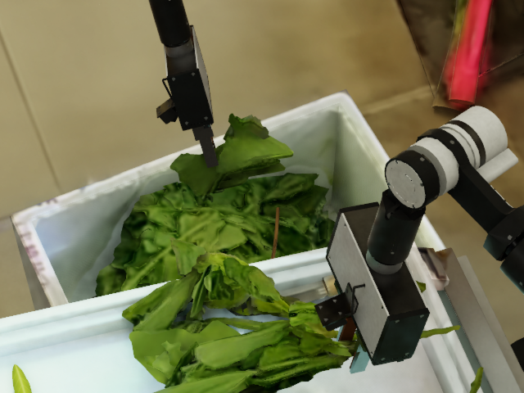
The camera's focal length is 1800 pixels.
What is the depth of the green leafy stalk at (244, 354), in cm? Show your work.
Actual size ≈ 19.6 cm
Opposite edges: (149, 372), (330, 338)
Apparent size = sqrt((330 - 149)^2 + (372 - 338)^2) = 184 px
Distance = focal length * actual size / apparent size = 1800 * 19.6 / 184 = 191.7 cm
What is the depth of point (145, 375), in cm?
202.4
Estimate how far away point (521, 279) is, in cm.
166.1
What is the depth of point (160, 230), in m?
2.871
